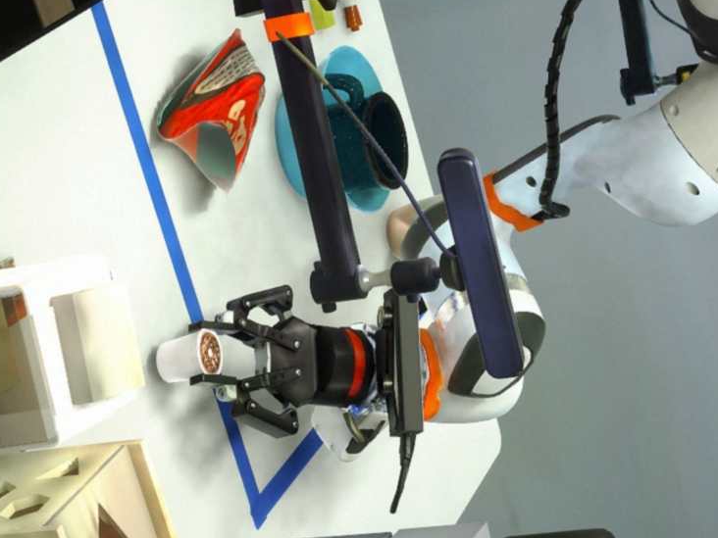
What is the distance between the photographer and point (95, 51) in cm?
180.9

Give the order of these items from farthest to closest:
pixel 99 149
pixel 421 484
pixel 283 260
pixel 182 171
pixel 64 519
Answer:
pixel 421 484
pixel 283 260
pixel 182 171
pixel 99 149
pixel 64 519

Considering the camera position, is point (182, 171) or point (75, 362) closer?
point (75, 362)

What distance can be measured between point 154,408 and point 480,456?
762 millimetres

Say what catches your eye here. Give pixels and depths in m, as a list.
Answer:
- red snack bag (209, 115): 1.869 m
- small cup (189, 360): 1.793 m

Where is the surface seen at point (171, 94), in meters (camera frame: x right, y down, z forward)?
(-0.173, -0.161, 1.891)

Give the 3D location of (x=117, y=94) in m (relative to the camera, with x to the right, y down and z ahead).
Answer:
(-0.216, -0.156, 1.833)

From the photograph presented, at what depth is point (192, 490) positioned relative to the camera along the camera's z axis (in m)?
1.863

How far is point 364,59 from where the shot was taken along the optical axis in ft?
7.126

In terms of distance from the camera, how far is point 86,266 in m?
1.491

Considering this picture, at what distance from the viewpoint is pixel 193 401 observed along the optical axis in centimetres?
188.6

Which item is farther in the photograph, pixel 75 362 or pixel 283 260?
pixel 283 260

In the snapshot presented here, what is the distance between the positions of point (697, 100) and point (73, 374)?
63.3 cm

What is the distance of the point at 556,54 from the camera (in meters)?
1.754

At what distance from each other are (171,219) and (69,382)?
0.466 metres

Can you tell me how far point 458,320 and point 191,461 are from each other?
0.275m

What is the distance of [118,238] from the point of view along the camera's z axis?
180.2 centimetres

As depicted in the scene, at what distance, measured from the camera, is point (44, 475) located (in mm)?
1515
